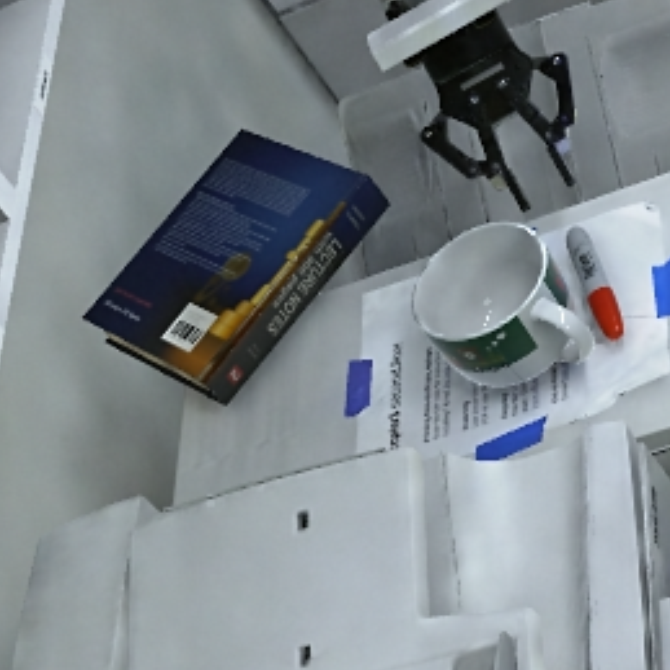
**Question:** At what distance from the camera does pixel (x=417, y=407) appear?
**Answer:** Close to 194 cm.

**Question:** In terms of depth, which comes first from the camera: pixel (x=195, y=102) or pixel (x=197, y=298)?
**Answer:** Pixel (x=197, y=298) is the nearer one.

**Question:** Would you say pixel (x=666, y=291) sits under 300 cm away from the camera?
**Answer:** yep

